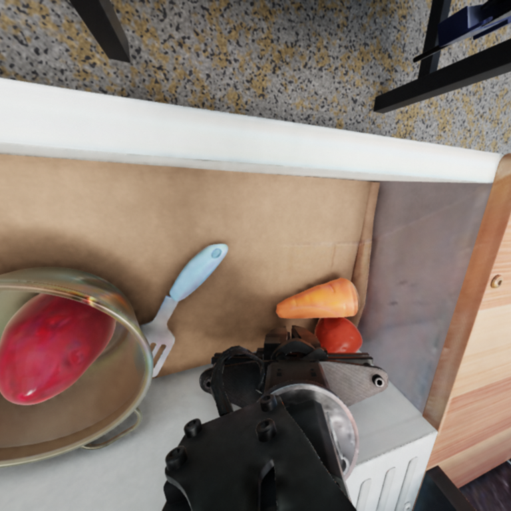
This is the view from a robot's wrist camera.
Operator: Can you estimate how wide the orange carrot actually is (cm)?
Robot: 2.5 centimetres
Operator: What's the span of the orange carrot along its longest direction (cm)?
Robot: 5.6 centimetres
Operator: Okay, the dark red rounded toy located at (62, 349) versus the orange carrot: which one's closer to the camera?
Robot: the dark red rounded toy
